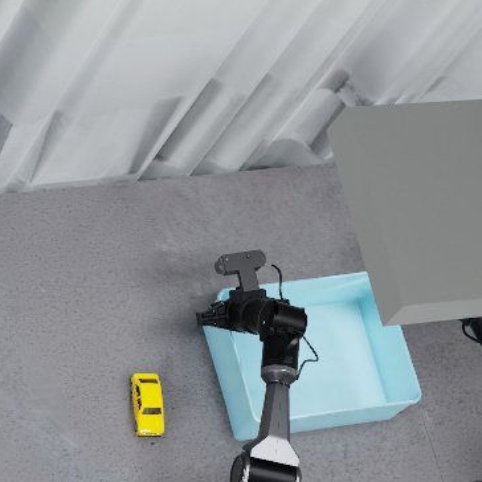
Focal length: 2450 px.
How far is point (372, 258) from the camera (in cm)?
230.2
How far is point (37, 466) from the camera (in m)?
3.898
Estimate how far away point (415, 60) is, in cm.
410.7
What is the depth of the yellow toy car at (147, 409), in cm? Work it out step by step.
True size ≈ 10.6 cm
Edge pixels: (144, 373), (150, 436)
Size in the image = sqrt((150 - 144)^2 + (436 - 373)^2) = 63 px
Depth = focal length * true size / size in the image = 2450 * 10.6 / 63 = 412.2 cm
